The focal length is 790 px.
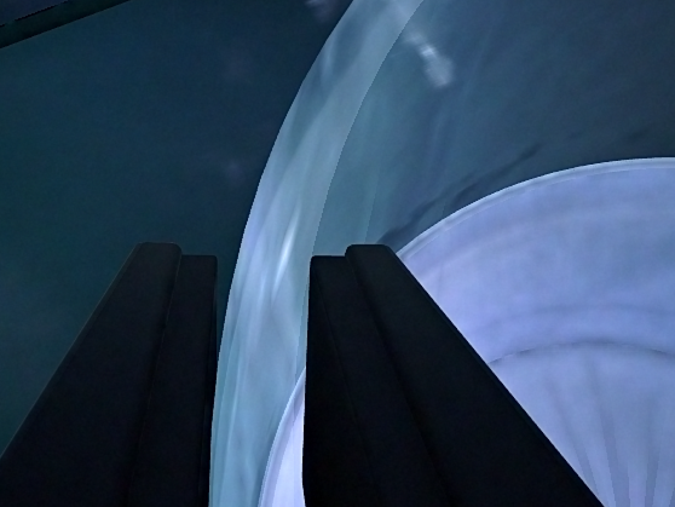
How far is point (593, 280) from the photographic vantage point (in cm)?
21.2

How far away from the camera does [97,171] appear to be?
277 millimetres

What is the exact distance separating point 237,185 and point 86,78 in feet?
0.26

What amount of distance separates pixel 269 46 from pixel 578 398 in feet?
0.55

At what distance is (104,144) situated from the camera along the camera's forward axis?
0.925 ft

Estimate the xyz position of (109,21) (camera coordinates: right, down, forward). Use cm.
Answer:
(-9.2, -9.4, 30.9)

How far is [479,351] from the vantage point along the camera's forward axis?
22.5cm

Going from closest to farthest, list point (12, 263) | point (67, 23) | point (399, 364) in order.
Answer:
point (399, 364), point (12, 263), point (67, 23)

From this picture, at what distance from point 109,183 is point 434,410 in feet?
0.82

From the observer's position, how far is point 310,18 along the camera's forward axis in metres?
0.30

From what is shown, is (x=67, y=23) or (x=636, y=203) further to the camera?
(x=67, y=23)

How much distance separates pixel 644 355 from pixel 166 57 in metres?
0.20

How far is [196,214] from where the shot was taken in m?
0.27

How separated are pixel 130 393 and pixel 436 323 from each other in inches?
0.83

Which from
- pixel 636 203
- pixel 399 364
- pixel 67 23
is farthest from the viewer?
pixel 67 23

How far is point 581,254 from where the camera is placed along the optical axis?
20.1cm

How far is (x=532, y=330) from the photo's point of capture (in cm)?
22.6

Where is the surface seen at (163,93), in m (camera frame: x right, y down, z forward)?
(-0.065, -0.060, 0.291)

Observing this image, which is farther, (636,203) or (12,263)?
(12,263)

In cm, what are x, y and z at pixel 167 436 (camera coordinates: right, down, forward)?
(-0.9, 0.9, 4.0)

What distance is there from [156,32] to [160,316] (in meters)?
0.28

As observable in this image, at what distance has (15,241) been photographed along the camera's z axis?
265 mm
